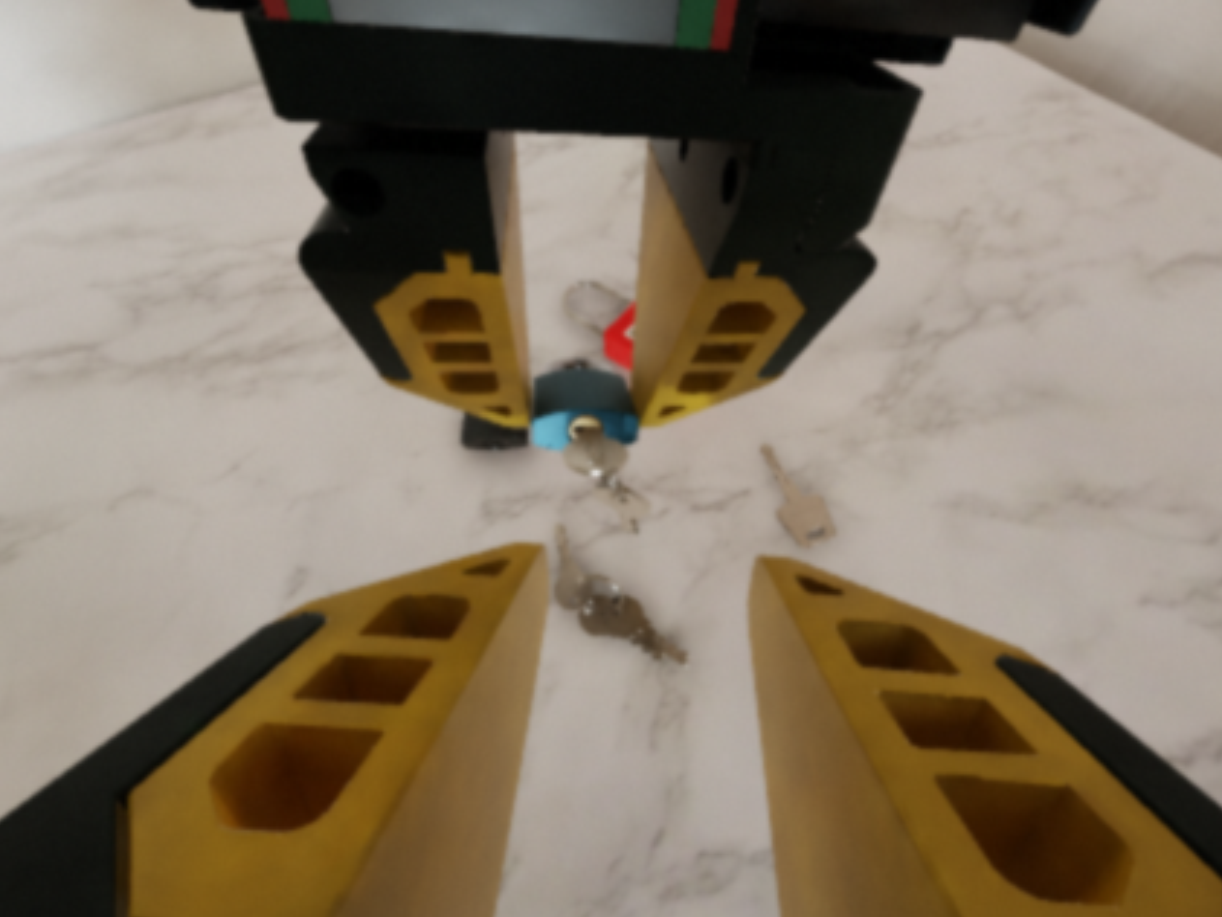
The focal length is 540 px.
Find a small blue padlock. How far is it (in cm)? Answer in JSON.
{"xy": [584, 390], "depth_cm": 13.0}
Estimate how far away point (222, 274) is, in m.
0.329
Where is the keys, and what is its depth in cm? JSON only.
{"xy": [608, 451], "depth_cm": 11.4}
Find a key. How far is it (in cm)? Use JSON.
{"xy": [802, 515], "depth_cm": 24.3}
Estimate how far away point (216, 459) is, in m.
0.263
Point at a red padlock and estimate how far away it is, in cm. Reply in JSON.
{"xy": [616, 332], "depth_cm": 27.6}
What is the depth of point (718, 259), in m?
0.075
